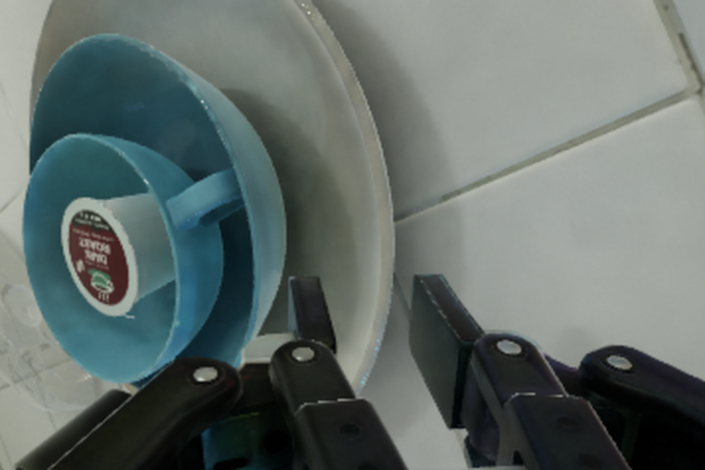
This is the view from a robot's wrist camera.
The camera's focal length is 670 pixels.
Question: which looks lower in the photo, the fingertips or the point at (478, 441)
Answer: The point at (478, 441).

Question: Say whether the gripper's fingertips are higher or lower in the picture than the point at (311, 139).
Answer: Lower.

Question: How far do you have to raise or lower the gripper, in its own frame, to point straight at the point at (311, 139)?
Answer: 26 millimetres up.

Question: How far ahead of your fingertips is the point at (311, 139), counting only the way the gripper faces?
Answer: 91 millimetres.

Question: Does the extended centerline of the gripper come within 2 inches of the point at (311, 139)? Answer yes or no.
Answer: yes

